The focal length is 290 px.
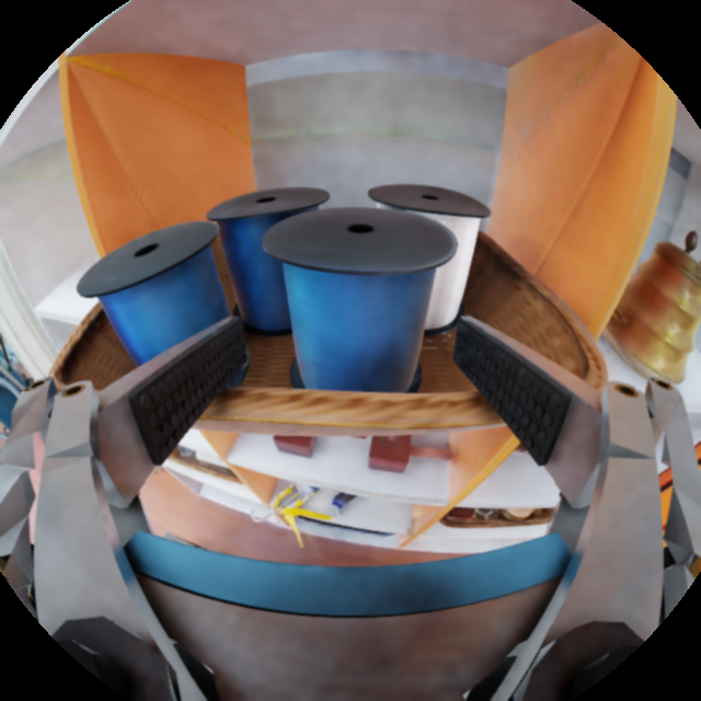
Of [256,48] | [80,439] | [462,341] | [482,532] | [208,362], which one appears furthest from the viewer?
[482,532]

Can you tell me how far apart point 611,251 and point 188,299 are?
242mm

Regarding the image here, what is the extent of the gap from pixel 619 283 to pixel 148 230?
15.63 inches

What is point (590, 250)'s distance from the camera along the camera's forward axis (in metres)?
0.134

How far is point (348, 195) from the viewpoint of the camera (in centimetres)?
40.6

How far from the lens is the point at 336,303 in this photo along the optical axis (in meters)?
0.114

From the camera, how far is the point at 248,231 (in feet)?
0.534

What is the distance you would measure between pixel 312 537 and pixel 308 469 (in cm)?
62.0

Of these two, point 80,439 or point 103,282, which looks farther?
point 103,282

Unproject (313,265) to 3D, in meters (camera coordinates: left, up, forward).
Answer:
(0.013, 0.030, 0.096)

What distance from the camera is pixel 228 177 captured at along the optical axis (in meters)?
0.332

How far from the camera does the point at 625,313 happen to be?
0.646 feet

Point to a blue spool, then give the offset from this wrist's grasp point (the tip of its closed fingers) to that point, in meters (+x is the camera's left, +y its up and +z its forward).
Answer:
[376,297], offset (-0.010, 0.011, -0.025)

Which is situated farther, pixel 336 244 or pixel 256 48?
pixel 256 48

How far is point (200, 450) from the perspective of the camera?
0.457 m

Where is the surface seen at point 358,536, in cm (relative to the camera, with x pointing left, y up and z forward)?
(-2.8, -64.3, 84.4)

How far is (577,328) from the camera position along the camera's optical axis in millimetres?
138

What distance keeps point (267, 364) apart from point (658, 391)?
0.671ft
